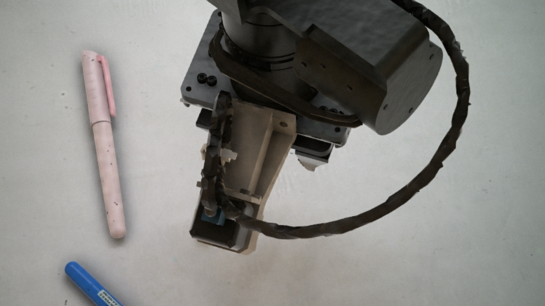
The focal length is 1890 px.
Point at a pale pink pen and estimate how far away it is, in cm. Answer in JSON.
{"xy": [104, 130], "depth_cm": 125.2}
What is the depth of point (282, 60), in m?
1.055
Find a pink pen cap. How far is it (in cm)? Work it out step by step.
Location: (90, 83)
Opposite edges: (86, 89), (111, 85)
Size in pixels = √((111 - 86)² + (89 - 85)²) = 25 px
Actual size ≈ 1.7 cm
Depth = focal length × actual size / size in pixels = 1890 × 1.7 / 25 = 128.5 cm
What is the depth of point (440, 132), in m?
1.259
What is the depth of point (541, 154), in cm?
125.0
